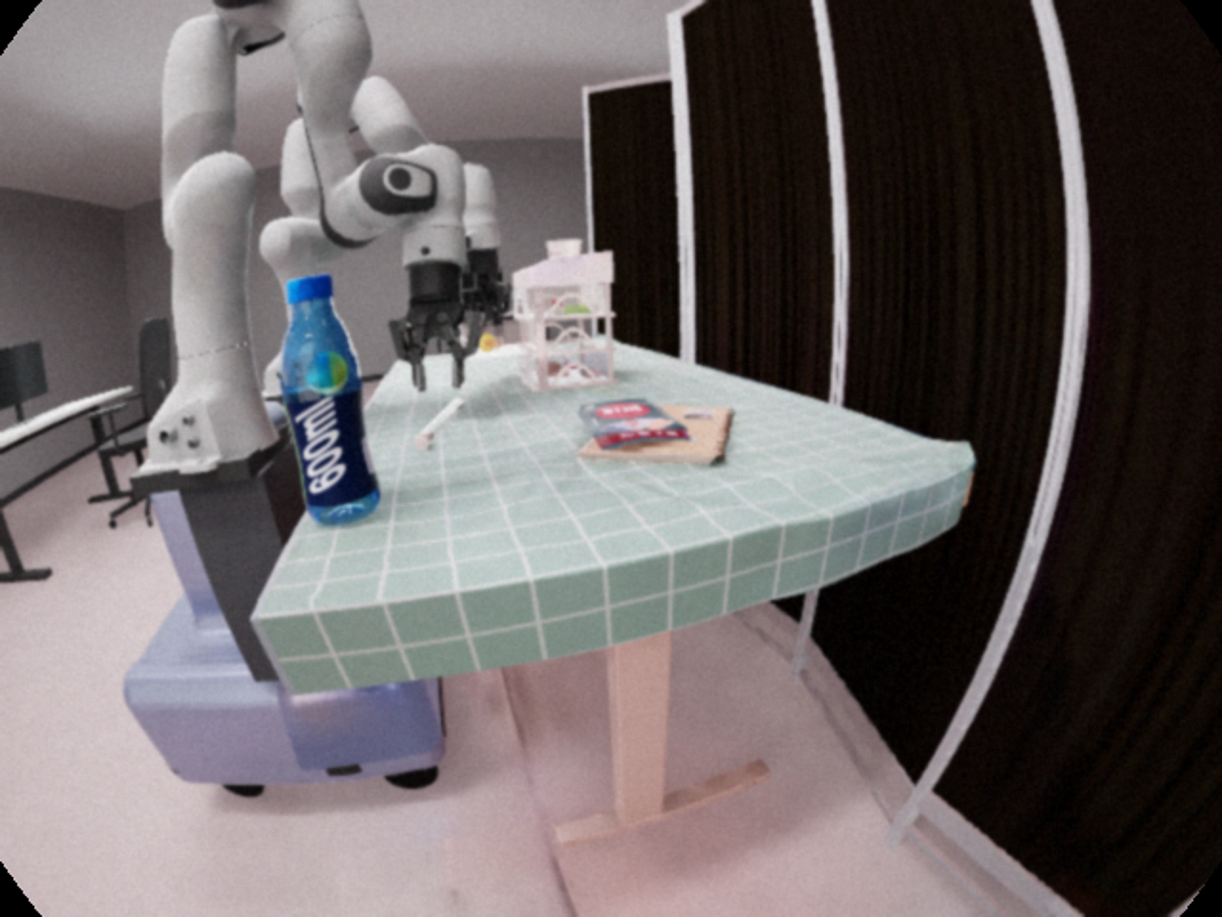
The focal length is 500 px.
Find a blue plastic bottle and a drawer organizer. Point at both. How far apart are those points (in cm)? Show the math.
Blue plastic bottle: pixel (331, 413), depth ≈ 35.5 cm
Drawer organizer: pixel (558, 300), depth ≈ 84.1 cm
Difference across the image ≈ 27.0 cm
Depth difference = 84.1 - 35.5 = 48.6 cm
Straight-line distance = sqrt(difference across the image^2 + depth difference^2) = sqrt(27.0^2 + 48.6^2) = 55.6 cm
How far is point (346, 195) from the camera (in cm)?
52.1
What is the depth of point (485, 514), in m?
0.41
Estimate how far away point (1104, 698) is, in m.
0.33
